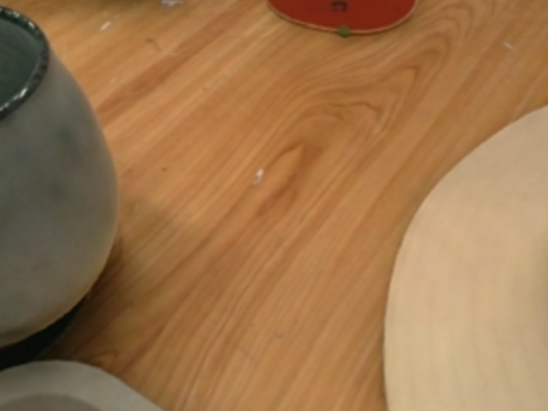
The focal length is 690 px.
What is the depth value of the spot at (71, 353) (millimeters)? Answer: Maybe 237 millimetres.
What is the depth value of the red round coaster at (353, 2) (millimeters)? Answer: Maybe 396 millimetres.
What is the depth value of the spot at (387, 317) (millimeters)? Answer: Maybe 237 millimetres.
What is the depth value of the spot at (365, 50) (millimeters)? Answer: Maybe 366 millimetres.
What is the depth value of the spot at (485, 0) (millimeters)? Answer: Maybe 401 millimetres.
What is the depth value of the spot at (529, 243) (millimeters)? Answer: Maybe 232 millimetres.
Say whether the spot at (413, 217) is located less than 600 millimetres from the camera that shot this. Reply YES or NO. Answer: YES
Please determine how far apart the spot at (284, 147) and the red round coaster at (353, 2) are. Use millimeters. Answer: Roughly 131 millimetres in a straight line.
